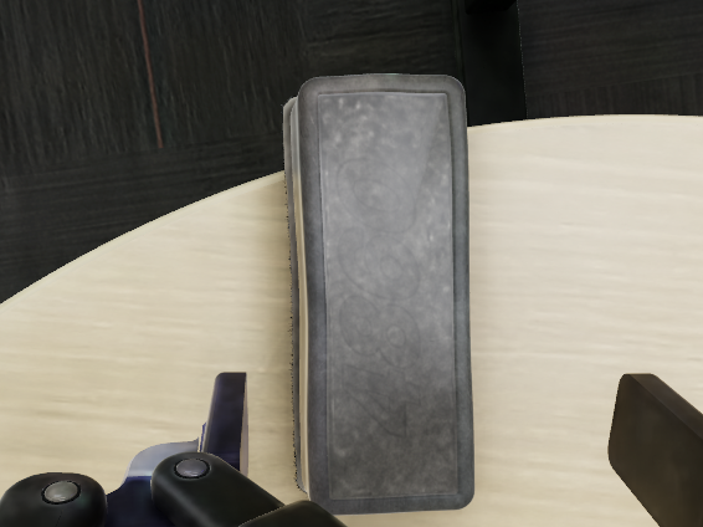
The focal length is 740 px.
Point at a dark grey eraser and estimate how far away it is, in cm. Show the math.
Pixel: (389, 239)
Endpoints: (372, 73), (388, 513)
Size in pixels = sqrt((388 - 372)^2 + (513 - 73)^2) = 440 px
Physical size: about 12.4 cm
Distance = focal length * physical size / size in pixels = 740 * 12.4 / 440 = 20.9 cm
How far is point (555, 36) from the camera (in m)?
0.909
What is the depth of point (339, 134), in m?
0.205
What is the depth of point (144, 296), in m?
0.236
